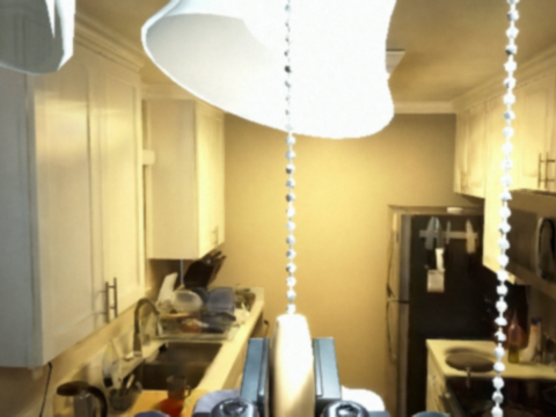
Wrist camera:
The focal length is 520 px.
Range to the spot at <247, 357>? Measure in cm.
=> Approximately 15.9 centimetres.
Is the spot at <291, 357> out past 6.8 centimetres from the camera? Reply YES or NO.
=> YES.
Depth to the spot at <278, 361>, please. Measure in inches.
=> Approximately 6.1 inches.
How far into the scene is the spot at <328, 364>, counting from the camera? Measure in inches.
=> Approximately 6.1 inches.
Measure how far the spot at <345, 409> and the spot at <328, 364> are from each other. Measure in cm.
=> Approximately 2.7 centimetres.
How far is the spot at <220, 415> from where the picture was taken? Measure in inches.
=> Approximately 5.0 inches.
